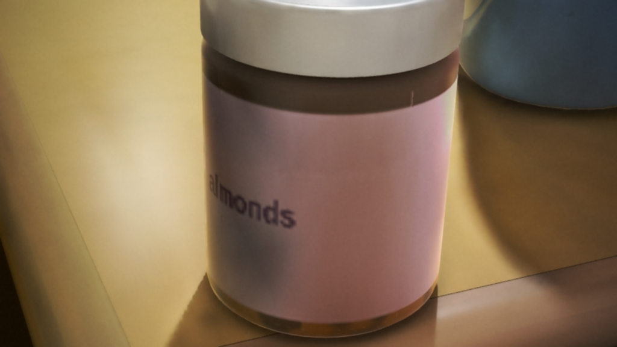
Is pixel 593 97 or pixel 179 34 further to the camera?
pixel 179 34

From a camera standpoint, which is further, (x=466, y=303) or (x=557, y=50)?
(x=557, y=50)

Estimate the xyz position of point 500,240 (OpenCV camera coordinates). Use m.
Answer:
(0.076, 0.026, 0.411)

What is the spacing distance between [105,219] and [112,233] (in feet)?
0.04

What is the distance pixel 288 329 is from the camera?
34.6cm

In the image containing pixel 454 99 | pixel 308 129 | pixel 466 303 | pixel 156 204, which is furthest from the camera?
pixel 156 204

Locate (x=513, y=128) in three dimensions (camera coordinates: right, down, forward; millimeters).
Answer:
(100, -22, 507)

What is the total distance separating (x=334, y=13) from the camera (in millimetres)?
296

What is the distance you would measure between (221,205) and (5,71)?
26.2 cm

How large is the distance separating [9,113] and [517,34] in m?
0.25

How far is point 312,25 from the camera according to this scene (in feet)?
0.97

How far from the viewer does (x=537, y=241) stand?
0.41 metres

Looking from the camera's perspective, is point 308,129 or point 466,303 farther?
point 466,303

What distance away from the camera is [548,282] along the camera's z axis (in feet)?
1.26

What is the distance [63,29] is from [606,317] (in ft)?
1.24

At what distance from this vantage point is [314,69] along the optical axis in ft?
0.99

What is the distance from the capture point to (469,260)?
39.7cm

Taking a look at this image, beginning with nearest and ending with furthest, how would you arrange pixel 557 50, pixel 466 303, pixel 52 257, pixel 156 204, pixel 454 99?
pixel 454 99, pixel 466 303, pixel 52 257, pixel 156 204, pixel 557 50

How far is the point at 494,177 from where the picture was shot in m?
0.46

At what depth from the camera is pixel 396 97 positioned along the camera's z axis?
31.2 cm

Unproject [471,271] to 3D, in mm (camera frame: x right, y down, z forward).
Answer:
(61, 37, 390)

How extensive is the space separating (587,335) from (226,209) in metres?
0.14
